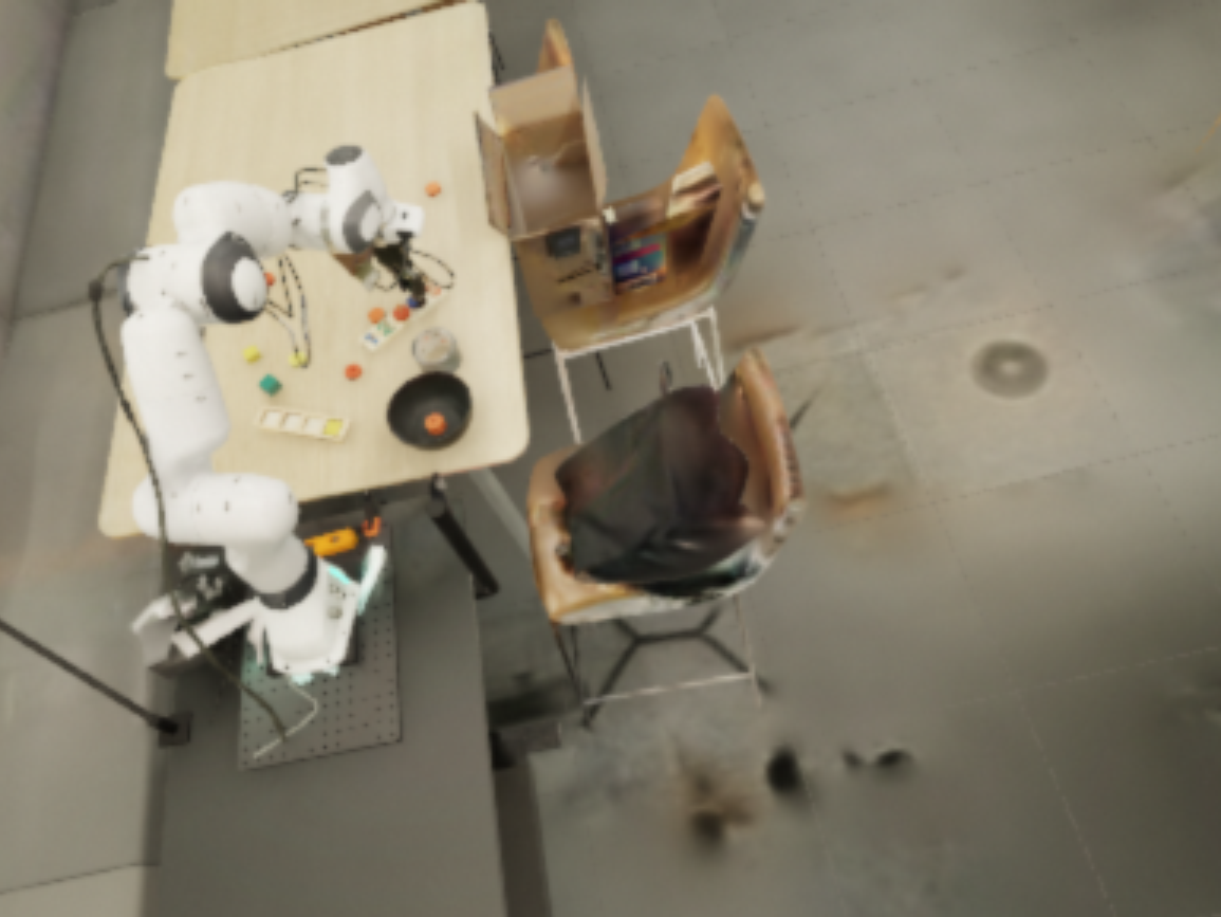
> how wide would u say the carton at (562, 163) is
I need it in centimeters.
My estimate is 27 cm.
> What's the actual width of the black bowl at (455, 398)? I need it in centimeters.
Probably around 16 cm.
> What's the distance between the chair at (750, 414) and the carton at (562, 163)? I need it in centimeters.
~92 cm
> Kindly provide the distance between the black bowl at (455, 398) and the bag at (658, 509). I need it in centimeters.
Approximately 47 cm.
